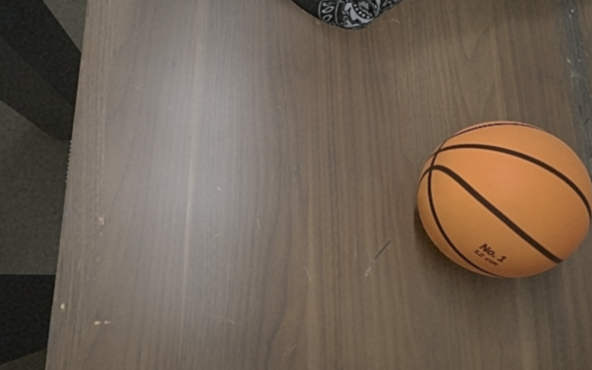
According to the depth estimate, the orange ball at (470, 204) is 0.346m from the camera.
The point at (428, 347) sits 0.424m from the camera.
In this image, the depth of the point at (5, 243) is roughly 1.216m.
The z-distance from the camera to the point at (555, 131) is 0.471m.
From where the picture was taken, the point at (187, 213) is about 0.422m away.
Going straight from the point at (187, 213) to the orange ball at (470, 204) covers 0.225m.
